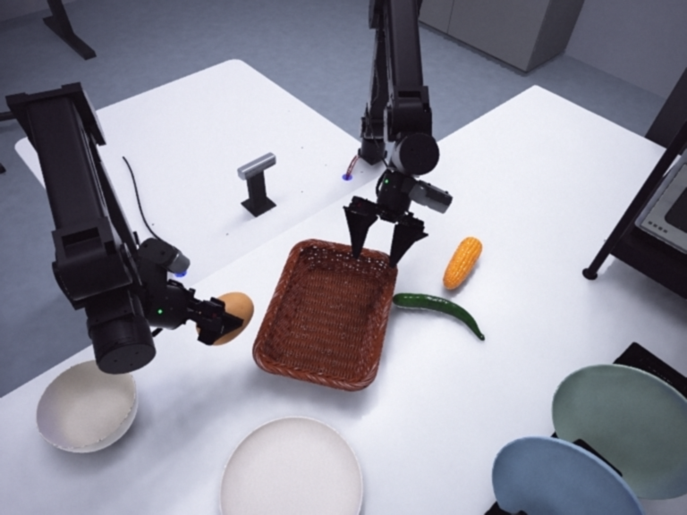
Input: please estimate depth for the metal shelf rack at 666,269
A rough figure will do.
Output: roughly 0.88 m
Input: Quick one: depth of point 338,272? A rough figure will do.
Output: roughly 0.97 m
Input: So which is further, the green vegetable at 403,300 or the beige bowl at 82,411?
Output: the green vegetable
Input: What's the range from the camera to the brown basket at 345,365? A rough figure will do.
Output: roughly 0.85 m
Input: Compute the depth of the yellow orange corn at 455,267 in camera coordinates. A rough figure will do.
Output: roughly 0.96 m
Input: What's the as-the-crow-flies distance from point 338,272 to the brown basket at 345,365? A rough figure will do.
Output: roughly 0.20 m
Input: Compared with point 149,220, is point 416,140 closer to the camera?
Output: yep
